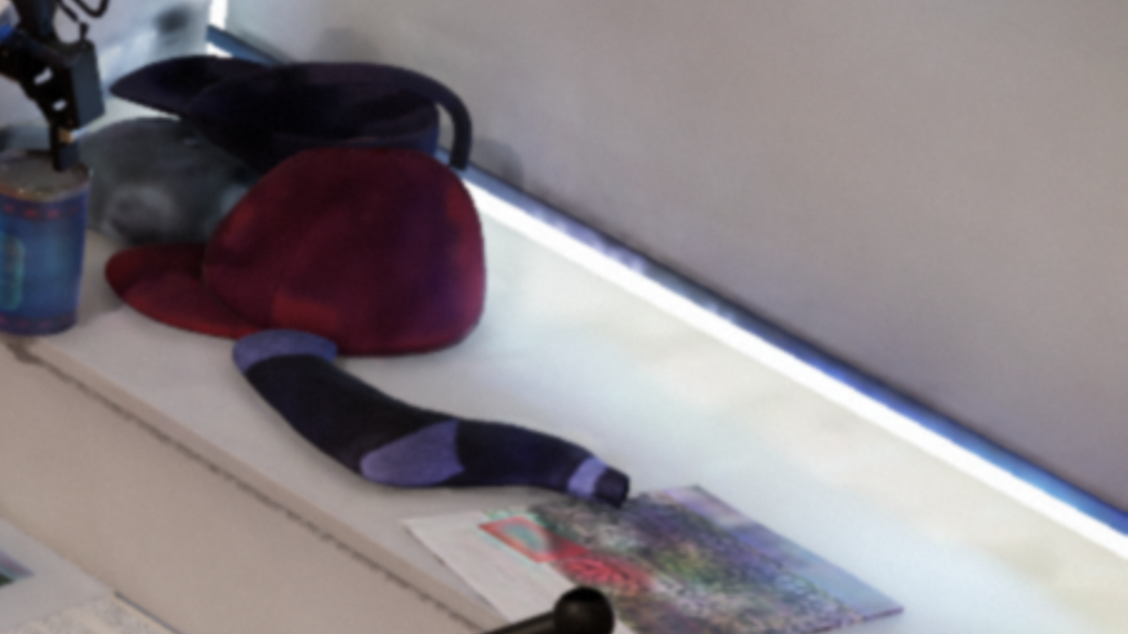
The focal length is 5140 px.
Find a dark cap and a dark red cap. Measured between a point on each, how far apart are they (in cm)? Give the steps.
Dark cap: at (390, 106), depth ≈ 384.2 cm
Dark red cap: at (395, 283), depth ≈ 367.5 cm
Offset across the image ≈ 13.8 cm
Depth offset = 384.2 − 367.5 = 16.7 cm
Total distance = √(offset across the image² + depth offset²) = √(13.8² + 16.7²) = 21.7 cm
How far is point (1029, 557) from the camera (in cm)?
350.8
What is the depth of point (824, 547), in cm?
349.3
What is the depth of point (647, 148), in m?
3.751
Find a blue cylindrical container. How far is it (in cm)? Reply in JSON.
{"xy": [31, 255], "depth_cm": 363.5}
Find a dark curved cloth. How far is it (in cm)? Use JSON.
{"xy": [442, 460], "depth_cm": 351.4}
